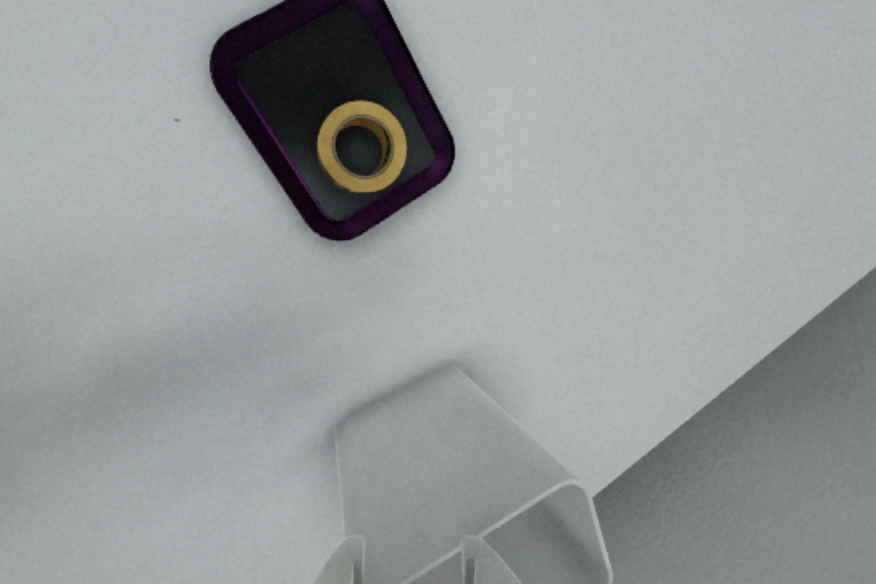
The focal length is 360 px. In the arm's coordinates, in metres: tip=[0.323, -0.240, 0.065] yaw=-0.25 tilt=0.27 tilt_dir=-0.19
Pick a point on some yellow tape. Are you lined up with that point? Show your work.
Yellow tape: pixel (396, 160)
Spot straight below the gripper: (350, 341)
Gap right in the image ~ 0.021 m
Gap up in the image ~ 0.098 m
Image right, in the arm's axes = (cos(yaw), sin(yaw)) = (cos(-0.25), sin(-0.25)) = (0.969, -0.247)
Image up, in the arm's axes = (-sin(yaw), cos(yaw)) = (0.247, 0.969)
Move = gap right * image right + gap up * image up = 0.021 * (0.969, -0.247) + 0.098 * (0.247, 0.969) = (0.045, 0.090) m
New position = tip + move = (0.323, -0.240) + (0.045, 0.090) = (0.368, -0.150) m
Distance to move = sqrt(0.045**2 + 0.090**2) = 0.101 m
Lined up (within 0.02 m)? 0.101 >= 0.02, so no
